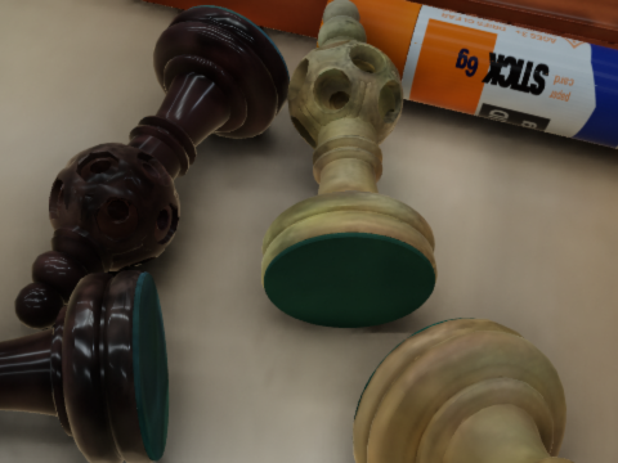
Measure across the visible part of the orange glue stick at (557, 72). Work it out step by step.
True size ≈ 2.0 cm
Opposite edges: (544, 132), (566, 38)
Size in the image = √((566 − 544)² + (132 − 38)²) = 97 px
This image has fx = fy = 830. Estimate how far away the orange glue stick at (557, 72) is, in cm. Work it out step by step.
Depth = focal length × true size / size in the image = 830 × 2.0 / 97 = 17.1 cm
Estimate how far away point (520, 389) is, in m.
0.11
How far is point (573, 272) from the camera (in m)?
0.16
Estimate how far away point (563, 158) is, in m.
0.18
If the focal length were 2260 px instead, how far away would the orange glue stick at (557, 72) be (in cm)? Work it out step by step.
Depth = focal length × true size / size in the image = 2260 × 2.0 / 97 = 46.6 cm
